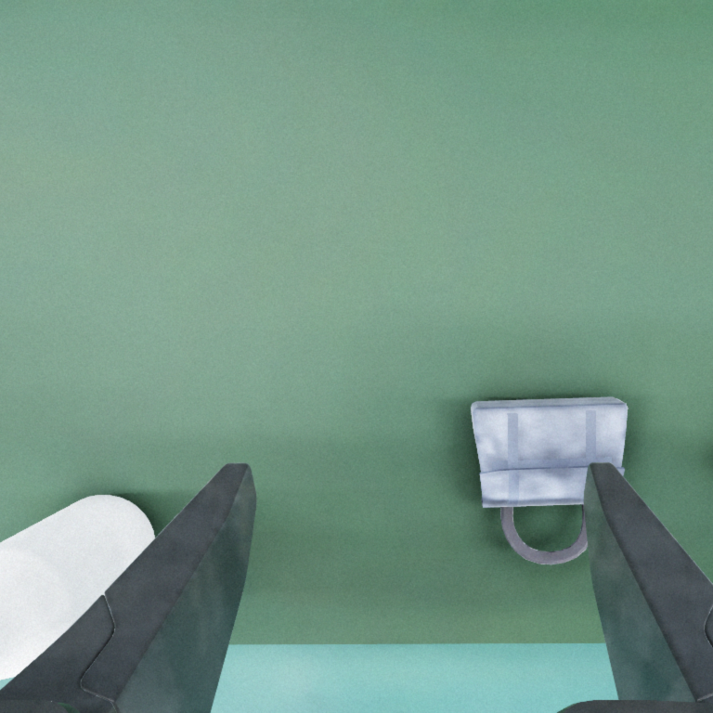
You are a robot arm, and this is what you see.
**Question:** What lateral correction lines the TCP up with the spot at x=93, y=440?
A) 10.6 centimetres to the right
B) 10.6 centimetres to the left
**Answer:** B)

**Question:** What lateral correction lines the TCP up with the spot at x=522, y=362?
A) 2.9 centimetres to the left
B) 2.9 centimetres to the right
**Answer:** B)

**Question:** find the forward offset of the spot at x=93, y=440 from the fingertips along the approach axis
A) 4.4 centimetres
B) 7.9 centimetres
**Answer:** B)

